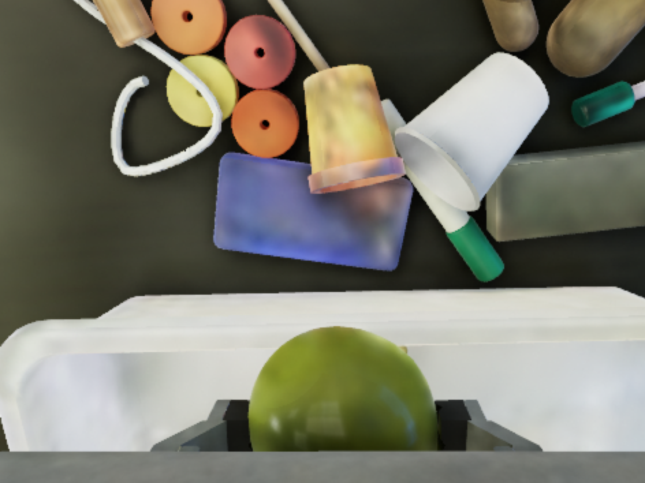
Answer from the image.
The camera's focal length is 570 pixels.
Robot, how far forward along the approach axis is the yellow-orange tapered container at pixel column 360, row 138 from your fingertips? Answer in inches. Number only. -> 3.6
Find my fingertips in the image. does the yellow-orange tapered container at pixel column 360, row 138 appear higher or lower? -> higher
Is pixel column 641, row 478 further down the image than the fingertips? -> yes
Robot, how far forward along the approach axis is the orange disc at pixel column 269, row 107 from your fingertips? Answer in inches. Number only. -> 5.1
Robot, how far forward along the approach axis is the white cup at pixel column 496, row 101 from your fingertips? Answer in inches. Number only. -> 3.8
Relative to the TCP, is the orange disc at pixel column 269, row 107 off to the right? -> no
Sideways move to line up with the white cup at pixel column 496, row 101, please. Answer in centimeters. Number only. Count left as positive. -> -7.0
